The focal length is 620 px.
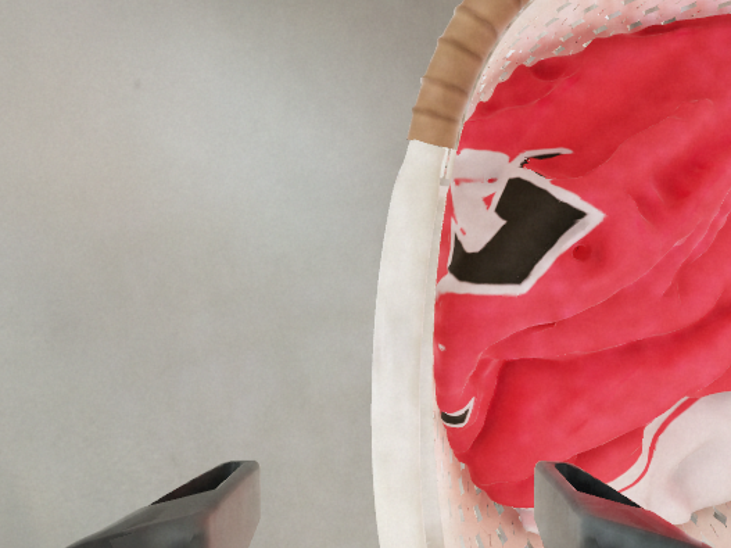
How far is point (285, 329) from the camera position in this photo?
301 mm

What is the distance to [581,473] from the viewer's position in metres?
0.086

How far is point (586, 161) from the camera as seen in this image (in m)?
0.203

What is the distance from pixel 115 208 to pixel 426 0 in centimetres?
17.1

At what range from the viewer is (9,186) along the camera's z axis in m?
0.297

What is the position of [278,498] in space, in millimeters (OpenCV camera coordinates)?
(-40, 106, 319)

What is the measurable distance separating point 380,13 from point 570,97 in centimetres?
10.6

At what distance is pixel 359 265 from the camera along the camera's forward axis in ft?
0.958

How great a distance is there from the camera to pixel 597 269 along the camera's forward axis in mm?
176

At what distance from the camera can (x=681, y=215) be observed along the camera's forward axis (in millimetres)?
175

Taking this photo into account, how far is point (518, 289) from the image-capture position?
0.175m

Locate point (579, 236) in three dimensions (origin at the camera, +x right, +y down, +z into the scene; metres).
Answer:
(0.063, -0.012, 0.175)

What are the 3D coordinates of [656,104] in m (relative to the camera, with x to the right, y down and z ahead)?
(0.102, -0.060, 0.203)

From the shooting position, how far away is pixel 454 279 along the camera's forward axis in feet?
0.602
